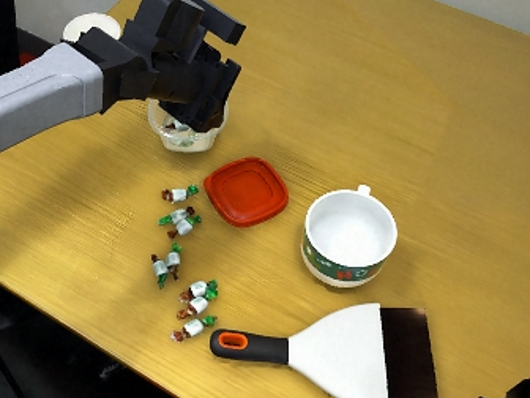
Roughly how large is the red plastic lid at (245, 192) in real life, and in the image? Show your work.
Actual size ≈ 11.4 cm
Endpoints: (214, 208), (279, 176)
Size in pixels = √((279 − 214)² + (208 − 176)²) = 72 px
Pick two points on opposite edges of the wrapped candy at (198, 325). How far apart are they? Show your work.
Actual size ≈ 7.0 cm
Endpoints: (172, 339), (218, 315)
Size in pixels = √((218 − 172)² + (339 − 315)²) = 52 px
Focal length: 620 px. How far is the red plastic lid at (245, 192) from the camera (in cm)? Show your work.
Depth = focal length × actual size / size in pixels = 620 × 11.4 / 72 = 98.2 cm
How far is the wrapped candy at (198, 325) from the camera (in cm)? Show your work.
Depth = focal length × actual size / size in pixels = 620 × 7.0 / 52 = 83.5 cm
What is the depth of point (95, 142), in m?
1.010
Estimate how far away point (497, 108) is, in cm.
104.5
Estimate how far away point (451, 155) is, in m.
0.993
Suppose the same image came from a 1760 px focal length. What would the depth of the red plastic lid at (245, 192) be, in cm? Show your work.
Depth = focal length × actual size / size in pixels = 1760 × 11.4 / 72 = 278.7 cm
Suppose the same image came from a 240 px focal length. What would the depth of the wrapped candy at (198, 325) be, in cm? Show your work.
Depth = focal length × actual size / size in pixels = 240 × 7.0 / 52 = 32.3 cm
